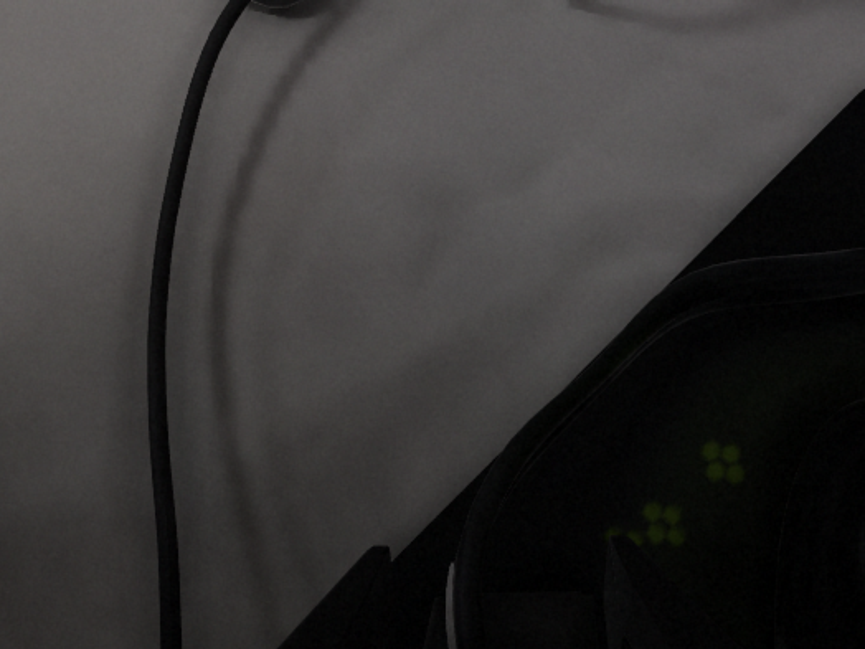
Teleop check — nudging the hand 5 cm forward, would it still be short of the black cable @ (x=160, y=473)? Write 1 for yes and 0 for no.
0
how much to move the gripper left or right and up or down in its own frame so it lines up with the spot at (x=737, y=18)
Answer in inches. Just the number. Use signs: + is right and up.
3.0, 3.3
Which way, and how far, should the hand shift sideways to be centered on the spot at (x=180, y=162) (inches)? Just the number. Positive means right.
-3.1
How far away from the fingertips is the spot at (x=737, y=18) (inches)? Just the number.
7.2
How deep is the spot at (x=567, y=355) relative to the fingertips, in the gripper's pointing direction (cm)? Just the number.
7.4
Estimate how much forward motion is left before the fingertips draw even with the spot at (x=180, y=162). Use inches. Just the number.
3.4
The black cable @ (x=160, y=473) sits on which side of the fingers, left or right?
left
